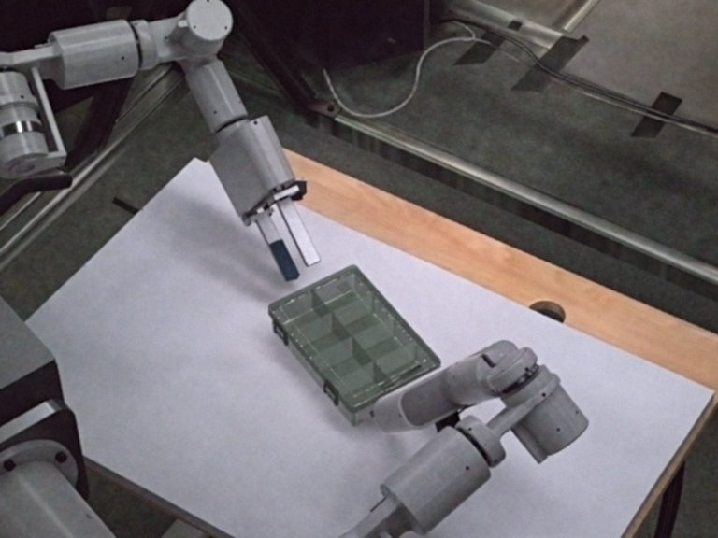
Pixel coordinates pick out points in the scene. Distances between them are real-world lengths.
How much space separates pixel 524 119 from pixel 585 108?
0.129 metres

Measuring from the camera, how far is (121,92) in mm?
3471

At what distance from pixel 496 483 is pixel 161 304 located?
1.673 feet

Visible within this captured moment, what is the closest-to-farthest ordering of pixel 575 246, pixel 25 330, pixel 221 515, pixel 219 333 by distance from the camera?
1. pixel 25 330
2. pixel 221 515
3. pixel 219 333
4. pixel 575 246

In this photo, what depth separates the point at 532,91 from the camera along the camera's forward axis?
365.8 cm

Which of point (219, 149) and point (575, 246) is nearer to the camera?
point (219, 149)

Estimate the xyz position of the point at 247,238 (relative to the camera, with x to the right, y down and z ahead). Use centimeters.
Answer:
(-15.0, -4.1, 242.1)

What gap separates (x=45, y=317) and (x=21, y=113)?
30.7 cm

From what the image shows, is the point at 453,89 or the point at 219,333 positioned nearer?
the point at 219,333

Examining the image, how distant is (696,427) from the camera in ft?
7.280

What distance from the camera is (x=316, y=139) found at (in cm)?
356.8

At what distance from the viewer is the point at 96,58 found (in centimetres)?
220.0

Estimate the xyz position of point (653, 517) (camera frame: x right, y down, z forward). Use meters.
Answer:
(0.480, 0.407, 2.940)

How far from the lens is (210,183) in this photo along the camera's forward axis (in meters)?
2.495

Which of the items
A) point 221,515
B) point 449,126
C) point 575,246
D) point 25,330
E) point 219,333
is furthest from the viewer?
point 449,126

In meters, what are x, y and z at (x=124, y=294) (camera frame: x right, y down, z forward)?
(-0.306, 0.034, 2.351)

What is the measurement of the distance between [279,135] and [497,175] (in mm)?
455

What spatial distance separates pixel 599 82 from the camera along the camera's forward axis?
3.683 meters

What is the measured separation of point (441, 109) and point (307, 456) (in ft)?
5.159

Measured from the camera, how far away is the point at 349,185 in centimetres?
252.2

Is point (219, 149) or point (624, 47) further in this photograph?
point (624, 47)

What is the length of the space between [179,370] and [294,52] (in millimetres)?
1516

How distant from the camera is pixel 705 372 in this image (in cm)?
228.4
